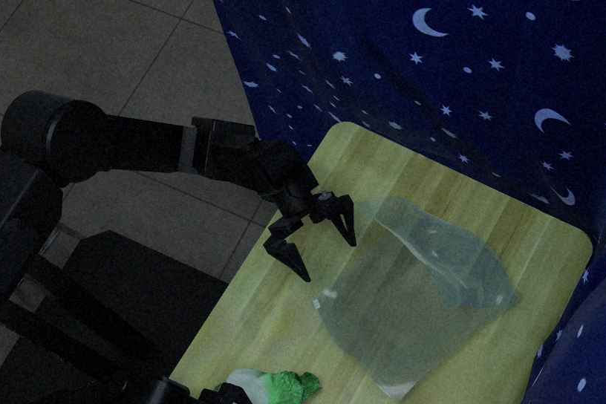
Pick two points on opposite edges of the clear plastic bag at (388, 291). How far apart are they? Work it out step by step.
Real span ≈ 32.9 cm
Edges: (331, 339), (463, 228)
Span in pixels = √((463 − 331)² + (339 − 228)²) = 172 px
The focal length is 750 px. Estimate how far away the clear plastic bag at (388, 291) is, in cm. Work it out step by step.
Distance from the camera = focal length × real span / span in pixels = 750 × 32.9 / 172 = 143.5 cm
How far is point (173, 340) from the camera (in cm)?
198.5
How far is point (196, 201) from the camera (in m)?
2.418
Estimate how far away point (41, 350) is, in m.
2.001
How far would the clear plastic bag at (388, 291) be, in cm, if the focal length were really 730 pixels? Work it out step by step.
Distance from the camera = focal length × real span / span in pixels = 730 × 32.9 / 172 = 139.6 cm
